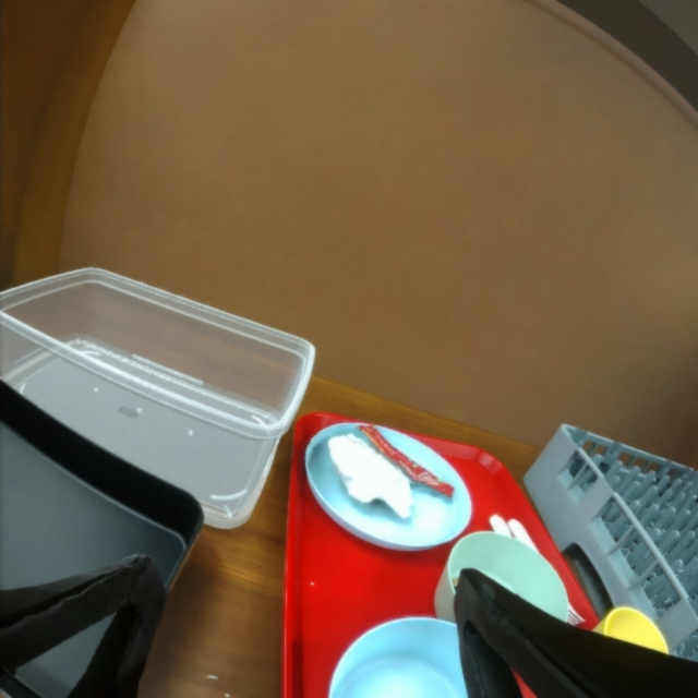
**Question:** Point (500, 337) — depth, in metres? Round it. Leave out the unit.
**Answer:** 0.54

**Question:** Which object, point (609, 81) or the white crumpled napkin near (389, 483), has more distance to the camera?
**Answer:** point (609, 81)

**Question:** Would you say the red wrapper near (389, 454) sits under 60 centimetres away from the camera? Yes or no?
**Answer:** yes

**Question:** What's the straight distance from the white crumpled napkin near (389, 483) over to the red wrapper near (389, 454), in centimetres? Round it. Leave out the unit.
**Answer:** 5

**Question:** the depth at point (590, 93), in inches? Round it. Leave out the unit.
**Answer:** 16

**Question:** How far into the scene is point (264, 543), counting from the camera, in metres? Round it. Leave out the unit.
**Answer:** 0.25

